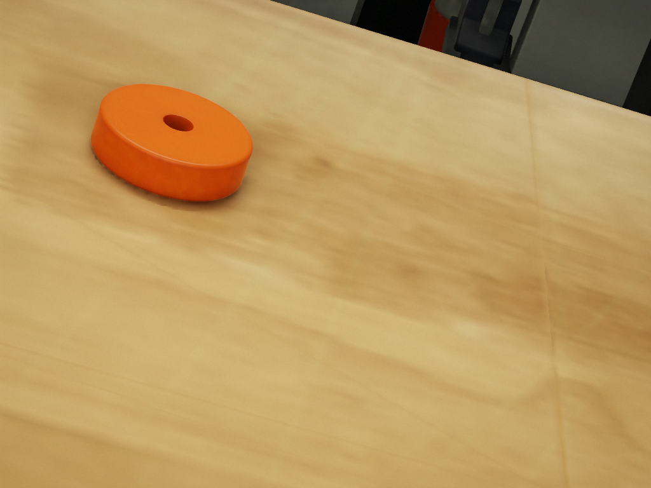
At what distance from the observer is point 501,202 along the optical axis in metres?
0.60

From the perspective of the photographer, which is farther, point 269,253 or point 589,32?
point 589,32

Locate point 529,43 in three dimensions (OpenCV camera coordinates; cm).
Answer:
(19.8, -19.5, 235.8)

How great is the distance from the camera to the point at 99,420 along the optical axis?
0.47 meters

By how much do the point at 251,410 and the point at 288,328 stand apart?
3.6cm

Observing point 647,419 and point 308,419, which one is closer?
point 308,419

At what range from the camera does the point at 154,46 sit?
24.27 inches

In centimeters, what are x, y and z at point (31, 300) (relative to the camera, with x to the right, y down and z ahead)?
(-6.0, 1.2, 49.8)

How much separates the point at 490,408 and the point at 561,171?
126 mm

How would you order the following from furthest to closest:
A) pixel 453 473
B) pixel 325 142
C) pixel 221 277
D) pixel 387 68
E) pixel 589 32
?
pixel 589 32
pixel 387 68
pixel 325 142
pixel 221 277
pixel 453 473

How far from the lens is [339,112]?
61.8 cm

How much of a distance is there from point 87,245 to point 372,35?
16.5cm

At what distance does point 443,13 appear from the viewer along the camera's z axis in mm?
832

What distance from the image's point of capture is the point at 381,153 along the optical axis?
0.60 meters

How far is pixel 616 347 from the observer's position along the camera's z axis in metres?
0.56

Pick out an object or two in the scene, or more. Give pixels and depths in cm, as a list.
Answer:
- orange disk (144, 149): 54.7 cm

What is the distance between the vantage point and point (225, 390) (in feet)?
1.61

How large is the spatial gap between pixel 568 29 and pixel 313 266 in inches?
72.12
